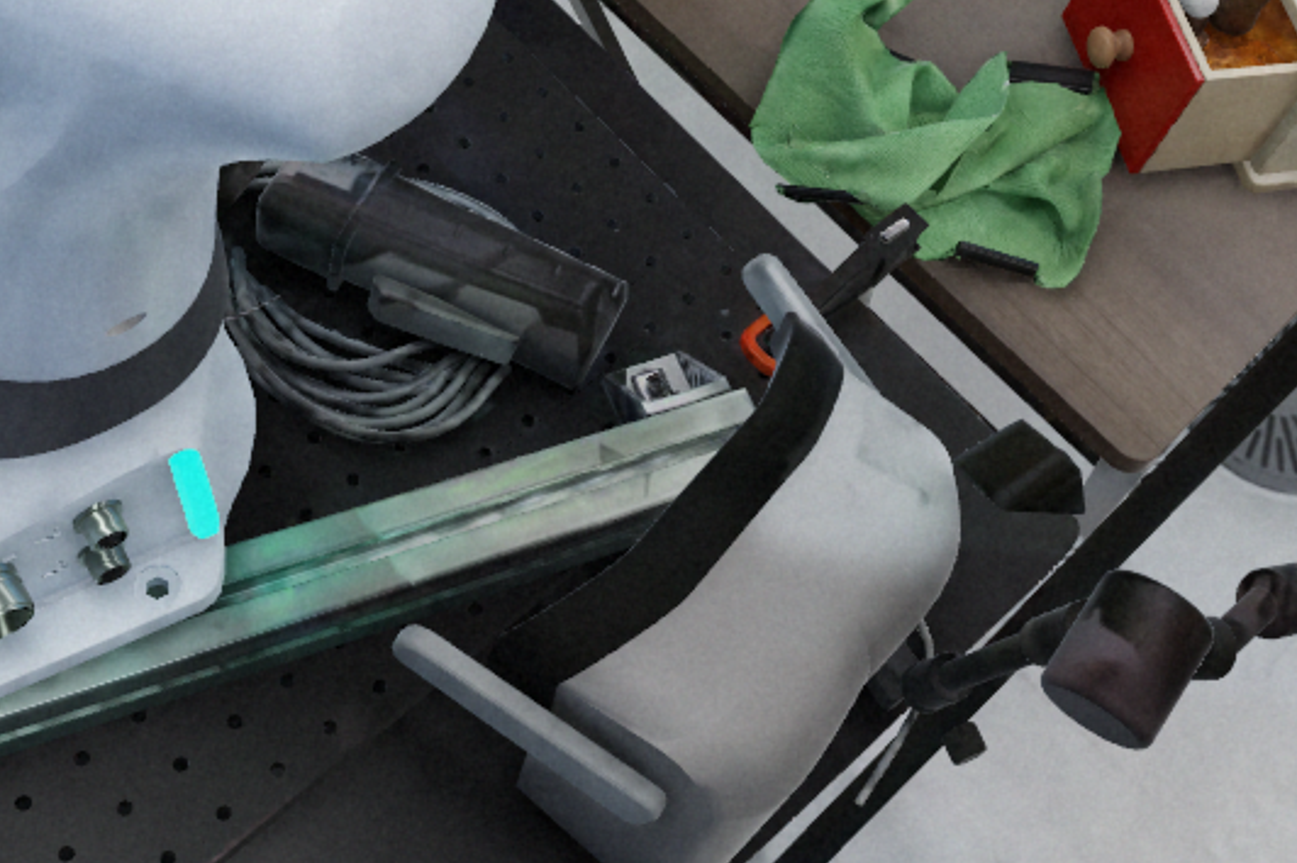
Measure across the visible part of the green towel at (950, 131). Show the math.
Real size ≈ 19.3 cm
Edge pixels: (780, 52), (1101, 201)
Apparent size = √((1101 − 780)² + (201 − 52)²) = 354 px
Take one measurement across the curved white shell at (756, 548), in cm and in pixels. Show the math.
Real size ≈ 20.8 cm
Edge pixels: (525, 794), (892, 404)
Apparent size = √((892 − 525)² + (794 − 404)²) = 536 px
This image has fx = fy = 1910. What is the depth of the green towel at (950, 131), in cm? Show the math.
Depth = focal length × real size ÷ apparent size = 1910 × 19.3 ÷ 354 = 104.1 cm
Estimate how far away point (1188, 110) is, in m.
1.033
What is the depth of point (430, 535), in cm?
76.4
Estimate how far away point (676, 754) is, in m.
0.631
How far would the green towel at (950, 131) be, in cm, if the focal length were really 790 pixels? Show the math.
Depth = focal length × real size ÷ apparent size = 790 × 19.3 ÷ 354 = 43.1 cm
